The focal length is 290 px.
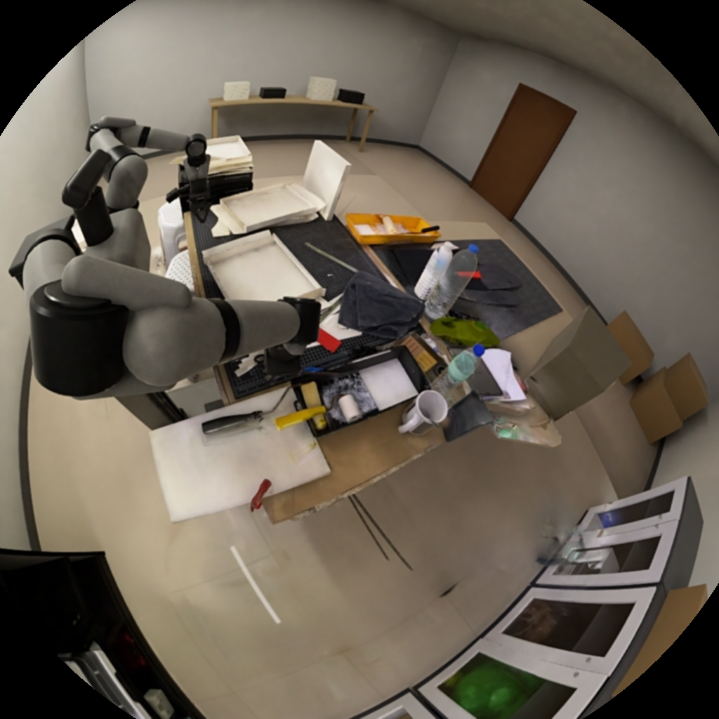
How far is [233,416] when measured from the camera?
1.953ft

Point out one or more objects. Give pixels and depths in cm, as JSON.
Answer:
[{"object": "yellow-handled paint roller", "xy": [283, 423], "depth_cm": 57.0}, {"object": "cutting mat", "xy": [529, 316], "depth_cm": 111.8}, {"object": "grey-brown carton", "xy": [585, 355], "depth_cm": 70.4}]

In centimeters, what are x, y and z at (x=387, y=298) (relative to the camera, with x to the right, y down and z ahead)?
(8.7, -18.9, 89.4)

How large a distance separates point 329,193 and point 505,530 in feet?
6.483

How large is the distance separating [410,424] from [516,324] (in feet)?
2.378

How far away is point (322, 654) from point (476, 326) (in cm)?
159.3

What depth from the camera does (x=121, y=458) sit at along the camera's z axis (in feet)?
3.606

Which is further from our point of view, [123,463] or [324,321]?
[123,463]

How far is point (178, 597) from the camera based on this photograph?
0.839m

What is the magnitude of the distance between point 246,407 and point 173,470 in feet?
0.758

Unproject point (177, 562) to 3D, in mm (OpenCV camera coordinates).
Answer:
(-847, 945, 935)

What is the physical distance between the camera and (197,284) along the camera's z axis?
0.802 m

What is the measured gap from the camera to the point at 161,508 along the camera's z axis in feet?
3.437

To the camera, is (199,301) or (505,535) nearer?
(199,301)

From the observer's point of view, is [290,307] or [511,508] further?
[511,508]

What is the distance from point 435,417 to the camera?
2.330 ft

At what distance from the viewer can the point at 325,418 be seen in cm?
65.6

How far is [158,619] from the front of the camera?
73.4 centimetres
